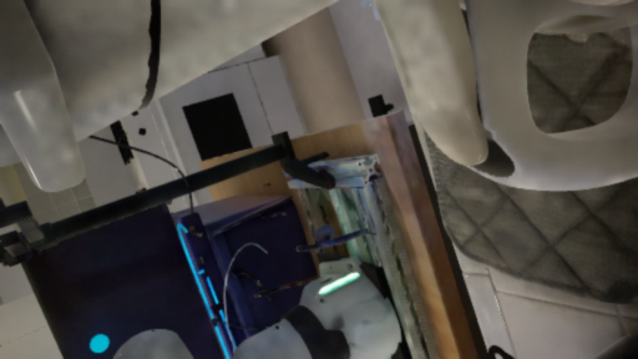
camera-to-surface at (383, 166) distance	694 millimeters.
the surface at (147, 263) depth (from camera)	942 millimeters.
farther one between the surface at (471, 112) and the surface at (116, 304)	The surface at (116, 304).
the surface at (585, 206) distance from viewpoint	312 millimeters.
farther from lens, the surface at (507, 234) or the surface at (592, 20)	The surface at (507, 234).
